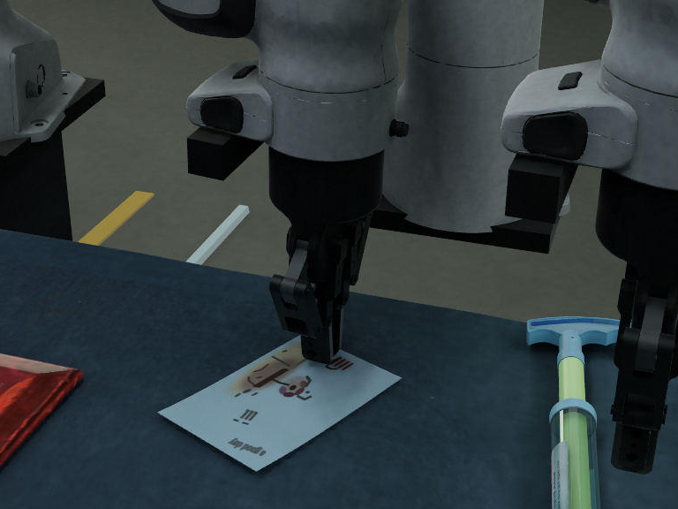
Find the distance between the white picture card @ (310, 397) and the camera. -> approx. 0.856 m
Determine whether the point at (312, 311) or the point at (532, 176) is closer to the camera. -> the point at (532, 176)
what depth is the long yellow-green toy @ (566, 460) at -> approx. 0.757 m
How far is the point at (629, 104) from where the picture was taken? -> approx. 0.576 m
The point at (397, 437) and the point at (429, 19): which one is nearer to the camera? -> the point at (397, 437)
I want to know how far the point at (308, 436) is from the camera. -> approx. 0.817 m
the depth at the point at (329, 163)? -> approx. 0.782 m
